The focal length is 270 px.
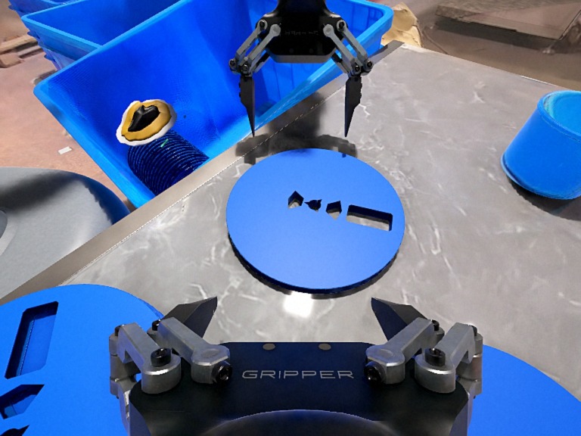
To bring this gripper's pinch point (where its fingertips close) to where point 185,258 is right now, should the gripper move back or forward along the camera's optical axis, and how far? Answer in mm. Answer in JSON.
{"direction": "forward", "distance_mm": 55}

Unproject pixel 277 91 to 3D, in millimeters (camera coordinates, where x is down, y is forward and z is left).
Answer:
(-436, 913, 46)

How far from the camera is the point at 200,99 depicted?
0.80 metres

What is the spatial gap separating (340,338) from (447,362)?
0.14 m

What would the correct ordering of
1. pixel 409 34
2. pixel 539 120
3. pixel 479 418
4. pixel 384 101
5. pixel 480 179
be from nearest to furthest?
1. pixel 479 418
2. pixel 539 120
3. pixel 480 179
4. pixel 384 101
5. pixel 409 34

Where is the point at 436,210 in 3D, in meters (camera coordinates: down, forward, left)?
(-0.008, 0.281, -0.154)

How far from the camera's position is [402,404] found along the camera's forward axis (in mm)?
67

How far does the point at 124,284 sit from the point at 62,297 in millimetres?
47

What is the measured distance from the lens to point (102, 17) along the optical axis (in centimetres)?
93.2

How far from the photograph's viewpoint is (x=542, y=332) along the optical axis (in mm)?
208

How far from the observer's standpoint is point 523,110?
15.59 inches

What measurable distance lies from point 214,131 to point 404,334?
0.93 m

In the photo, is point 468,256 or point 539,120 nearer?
point 468,256

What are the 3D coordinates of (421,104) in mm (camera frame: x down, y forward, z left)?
(-174, 405, -201)

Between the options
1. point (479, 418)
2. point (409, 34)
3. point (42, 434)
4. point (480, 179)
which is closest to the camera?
point (42, 434)

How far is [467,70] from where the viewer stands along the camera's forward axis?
47.1 centimetres

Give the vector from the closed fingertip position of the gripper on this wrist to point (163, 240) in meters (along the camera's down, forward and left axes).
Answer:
(-0.034, 0.067, 0.125)

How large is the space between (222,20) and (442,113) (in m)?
0.65

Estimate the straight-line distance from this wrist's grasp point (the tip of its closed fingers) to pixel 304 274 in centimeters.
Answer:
3.5

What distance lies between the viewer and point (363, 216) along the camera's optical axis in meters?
0.28

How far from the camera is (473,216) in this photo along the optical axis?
0.906 feet

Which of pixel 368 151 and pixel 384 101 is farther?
pixel 384 101

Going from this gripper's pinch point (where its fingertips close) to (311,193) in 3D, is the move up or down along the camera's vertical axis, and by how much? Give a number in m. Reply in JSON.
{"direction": "up", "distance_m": 0.081}

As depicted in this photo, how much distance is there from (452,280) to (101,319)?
27.5 centimetres

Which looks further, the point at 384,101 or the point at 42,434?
the point at 384,101

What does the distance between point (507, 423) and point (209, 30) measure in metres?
0.91

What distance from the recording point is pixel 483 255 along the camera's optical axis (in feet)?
0.81
